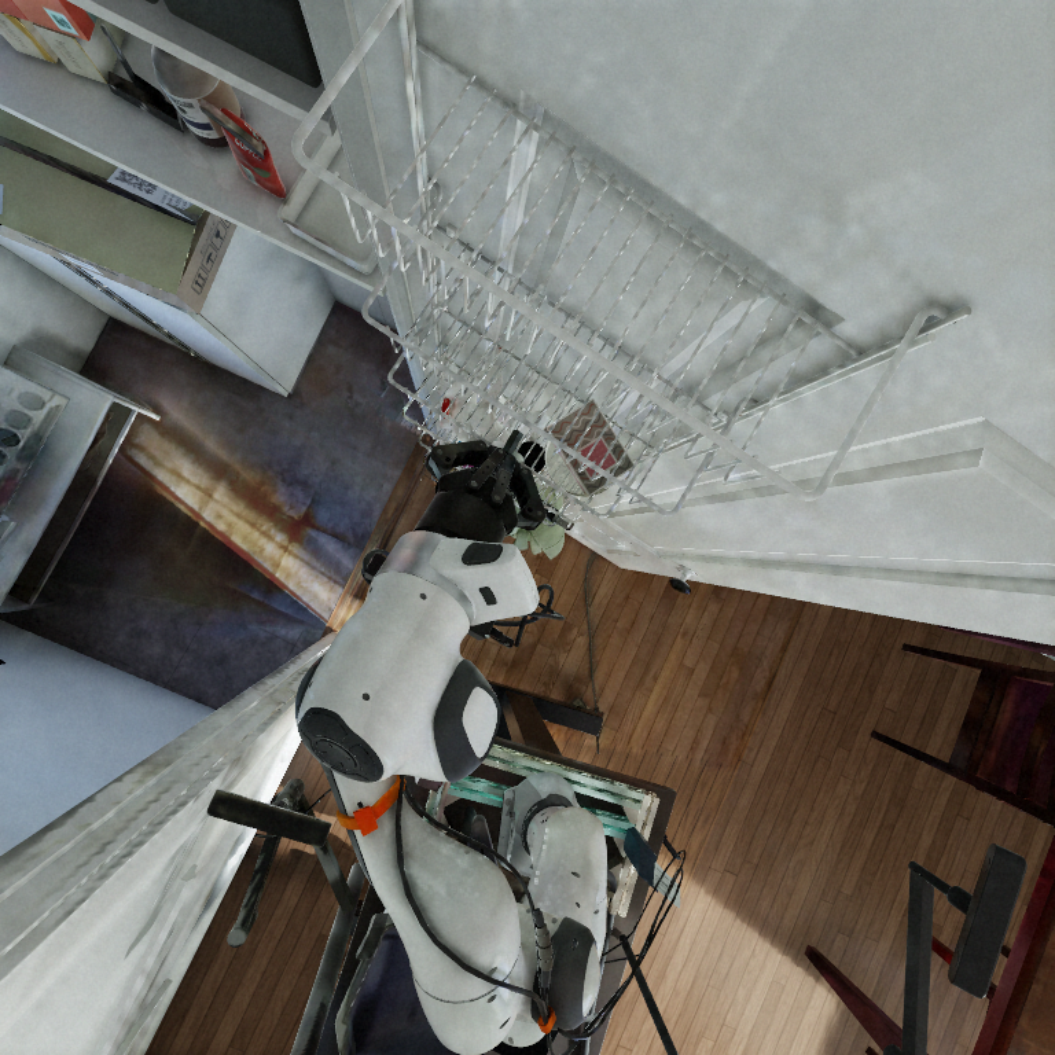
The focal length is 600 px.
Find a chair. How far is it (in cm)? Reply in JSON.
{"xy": [1022, 776], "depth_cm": 173.9}
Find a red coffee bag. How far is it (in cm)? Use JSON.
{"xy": [246, 140], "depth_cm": 80.1}
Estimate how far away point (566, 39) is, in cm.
28.2
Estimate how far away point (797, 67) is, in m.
0.234
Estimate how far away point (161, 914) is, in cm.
112.3
